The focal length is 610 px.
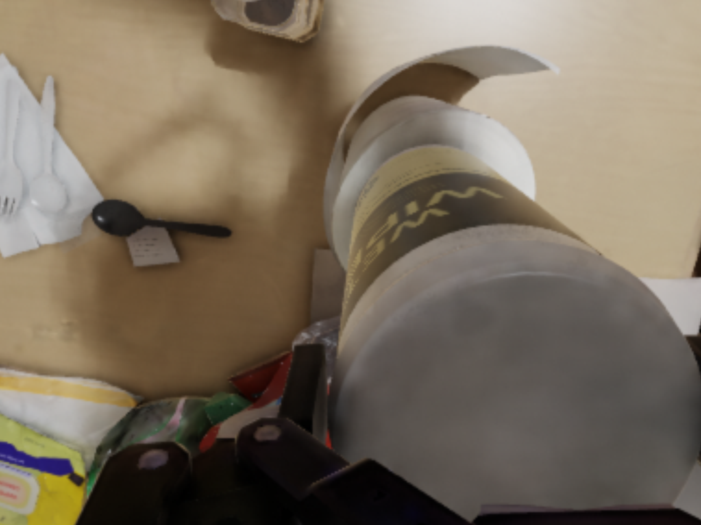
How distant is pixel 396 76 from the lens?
58.1cm

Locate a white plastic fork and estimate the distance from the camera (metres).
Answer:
[6,183], 0.623 metres

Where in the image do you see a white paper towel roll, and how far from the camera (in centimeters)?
[494, 139], 32.2 centimeters

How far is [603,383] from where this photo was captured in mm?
128

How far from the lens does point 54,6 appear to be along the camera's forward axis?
0.576 meters

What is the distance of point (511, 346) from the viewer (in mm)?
126

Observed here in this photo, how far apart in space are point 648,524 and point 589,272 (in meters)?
0.049

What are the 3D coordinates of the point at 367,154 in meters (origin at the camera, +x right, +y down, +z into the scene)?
(0.009, -0.058, 0.327)

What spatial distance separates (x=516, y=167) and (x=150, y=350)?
488 mm

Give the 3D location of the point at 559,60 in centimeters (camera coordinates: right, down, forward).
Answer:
(19.8, -19.1, 56.9)

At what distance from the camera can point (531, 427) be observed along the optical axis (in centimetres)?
13.3

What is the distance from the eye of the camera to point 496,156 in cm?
32.4

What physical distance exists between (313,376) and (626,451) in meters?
0.071

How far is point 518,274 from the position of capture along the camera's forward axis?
120 millimetres

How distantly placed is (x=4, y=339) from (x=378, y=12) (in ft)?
1.692

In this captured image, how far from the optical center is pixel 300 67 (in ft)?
1.910

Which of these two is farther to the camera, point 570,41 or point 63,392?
point 63,392

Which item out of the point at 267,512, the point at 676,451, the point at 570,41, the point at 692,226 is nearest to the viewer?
the point at 267,512

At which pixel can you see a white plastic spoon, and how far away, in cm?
[45, 191], 62.4 cm

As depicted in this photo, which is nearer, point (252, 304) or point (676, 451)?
point (676, 451)
